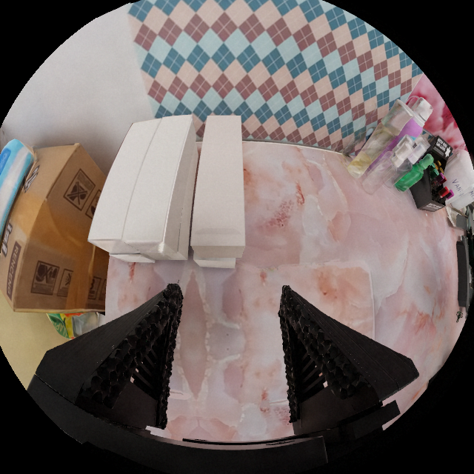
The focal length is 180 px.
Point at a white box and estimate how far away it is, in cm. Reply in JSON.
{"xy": [224, 145], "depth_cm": 16.2}
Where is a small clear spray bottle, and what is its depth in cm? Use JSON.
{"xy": [370, 184], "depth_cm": 23.8}
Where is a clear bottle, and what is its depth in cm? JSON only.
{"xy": [362, 163], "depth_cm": 23.0}
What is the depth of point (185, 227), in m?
0.197
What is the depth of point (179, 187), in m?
0.167
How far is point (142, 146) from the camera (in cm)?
16.3
